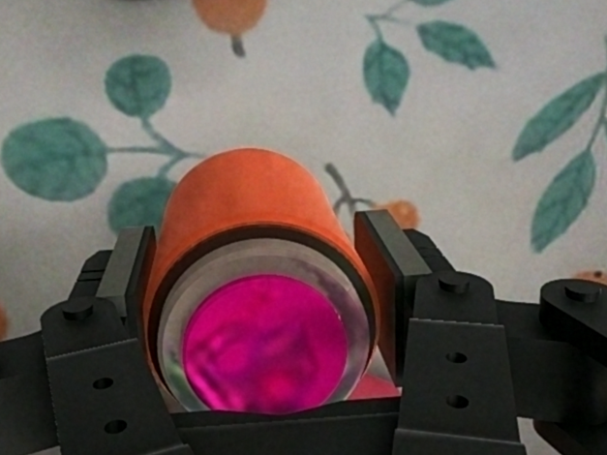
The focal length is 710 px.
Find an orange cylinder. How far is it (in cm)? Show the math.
Pixel: (267, 257)
Opposite edges: (149, 281), (372, 281)
Size in pixels = 372 − 149 = 223 px
Real size ≈ 4.1 cm
Distance from the camera = focal length × real size / size in pixels = 710 × 4.1 / 223 = 13.1 cm
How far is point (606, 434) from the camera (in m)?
0.11
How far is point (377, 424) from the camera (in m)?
0.08
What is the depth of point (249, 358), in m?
0.12
